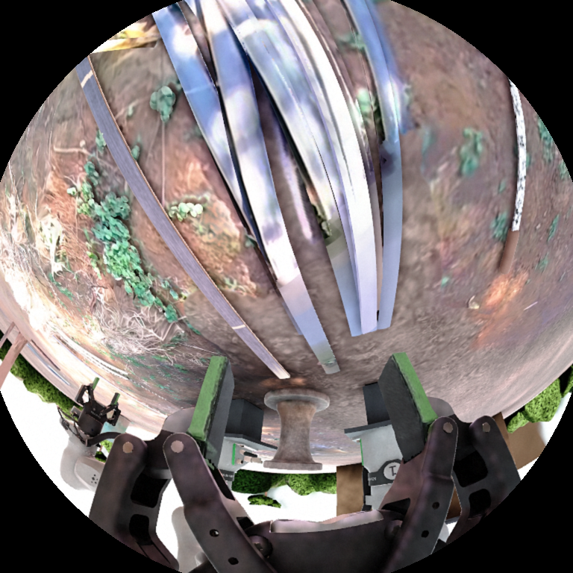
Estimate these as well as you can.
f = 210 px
(1) Distance-wise, which is closer to the fingertips: the long curved strip seen at column 262, row 213 or point column 260, row 67?
Solution: It would be the long curved strip seen at column 262, row 213.
(2) what sideways move puts the gripper in line with point column 330, row 88?
Solution: 27 mm to the right or so.
(3) To point the jaws dead-on at the long flat strip seen at column 143, row 186, how much should they move horizontally and vertically in the gripper frame?
Solution: Go 182 mm to the left and 93 mm up.
